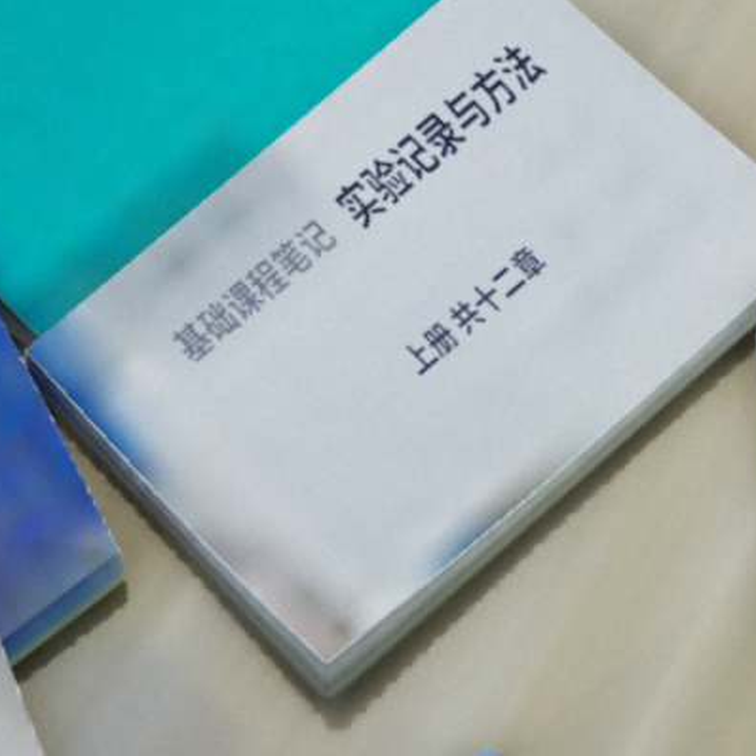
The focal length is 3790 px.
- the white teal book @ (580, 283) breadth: 14.2 centimeters
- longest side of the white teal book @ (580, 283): 20.7 centimeters
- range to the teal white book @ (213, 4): 116.4 centimeters
